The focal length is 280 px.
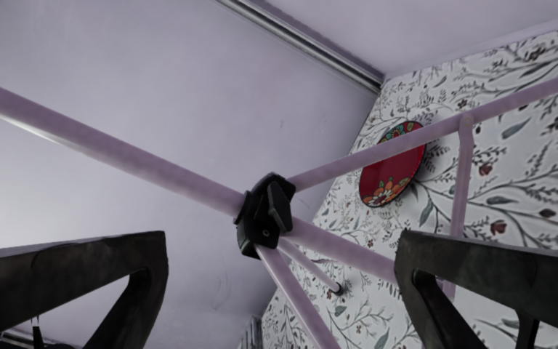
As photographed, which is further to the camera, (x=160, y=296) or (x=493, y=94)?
(x=493, y=94)

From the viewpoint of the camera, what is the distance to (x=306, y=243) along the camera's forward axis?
211 mm

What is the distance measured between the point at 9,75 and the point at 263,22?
1.926 ft

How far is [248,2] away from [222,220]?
20.95 inches

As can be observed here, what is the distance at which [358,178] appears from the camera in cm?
59.0

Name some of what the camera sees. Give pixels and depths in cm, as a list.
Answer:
- music stand [269,210]: 18.5 cm

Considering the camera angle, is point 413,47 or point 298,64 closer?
point 413,47

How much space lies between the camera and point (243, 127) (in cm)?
71.2

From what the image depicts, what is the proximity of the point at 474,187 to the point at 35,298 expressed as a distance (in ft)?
1.25

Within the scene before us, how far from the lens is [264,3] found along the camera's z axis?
66.1cm

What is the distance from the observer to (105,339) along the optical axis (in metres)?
0.07

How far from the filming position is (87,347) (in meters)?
0.07

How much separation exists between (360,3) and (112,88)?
0.57 m

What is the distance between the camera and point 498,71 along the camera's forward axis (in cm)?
36.1

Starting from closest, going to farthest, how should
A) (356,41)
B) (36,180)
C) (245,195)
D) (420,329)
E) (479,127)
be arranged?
(420,329)
(245,195)
(479,127)
(356,41)
(36,180)

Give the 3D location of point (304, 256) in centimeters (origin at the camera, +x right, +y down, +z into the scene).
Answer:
(2.8, 9.0, 31.0)

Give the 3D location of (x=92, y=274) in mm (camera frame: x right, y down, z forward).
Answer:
(-38, 20, 57)

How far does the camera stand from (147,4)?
635 millimetres
